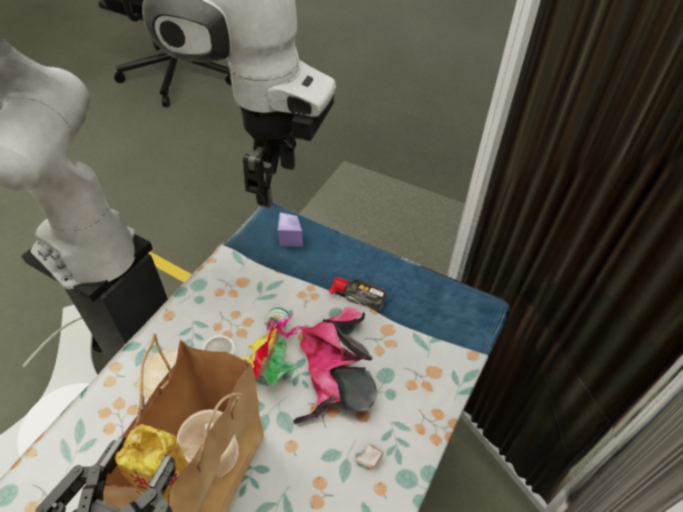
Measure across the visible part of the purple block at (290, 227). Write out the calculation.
True size ≈ 6.9 cm
Opposite edges: (290, 214), (290, 246)
Size in the image = 246 - 214 = 32 px
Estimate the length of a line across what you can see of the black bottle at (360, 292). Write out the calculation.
True size ≈ 8.3 cm
Opposite edges: (345, 287), (384, 301)
Size in the image = √((384 - 345)² + (301 - 287)²) = 41 px
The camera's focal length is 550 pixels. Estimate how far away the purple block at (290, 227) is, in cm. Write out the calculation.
Depth = focal length × true size / size in the image = 550 × 6.9 / 32 = 118.6 cm
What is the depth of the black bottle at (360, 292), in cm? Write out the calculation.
Depth = focal length × true size / size in the image = 550 × 8.3 / 41 = 111.3 cm
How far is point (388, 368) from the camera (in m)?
1.02
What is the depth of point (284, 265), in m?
1.18
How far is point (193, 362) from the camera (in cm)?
81.1
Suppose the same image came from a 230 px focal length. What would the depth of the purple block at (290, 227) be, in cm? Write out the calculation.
Depth = focal length × true size / size in the image = 230 × 6.9 / 32 = 49.6 cm
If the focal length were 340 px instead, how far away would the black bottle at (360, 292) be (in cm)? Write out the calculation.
Depth = focal length × true size / size in the image = 340 × 8.3 / 41 = 68.8 cm
